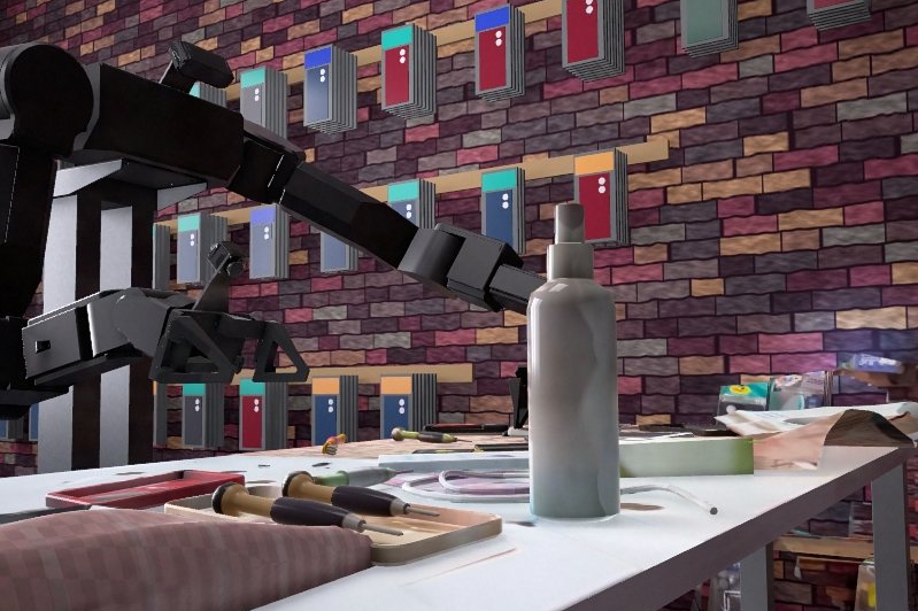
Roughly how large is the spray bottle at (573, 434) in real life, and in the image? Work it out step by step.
Physical size ≈ 12.8 cm
Edge pixels: (570, 278), (575, 522)
Apparent size = √((575 − 570)² + (522 − 278)²) = 244 px
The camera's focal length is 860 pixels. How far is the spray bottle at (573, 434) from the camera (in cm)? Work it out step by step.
Depth = focal length × physical size ÷ apparent size = 860 × 12.8 ÷ 244 = 45.1 cm
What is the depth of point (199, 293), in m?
2.772
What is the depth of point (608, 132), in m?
2.050
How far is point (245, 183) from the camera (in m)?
1.410
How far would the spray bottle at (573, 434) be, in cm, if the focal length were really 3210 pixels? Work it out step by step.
Depth = focal length × physical size ÷ apparent size = 3210 × 12.8 ÷ 244 = 168.4 cm
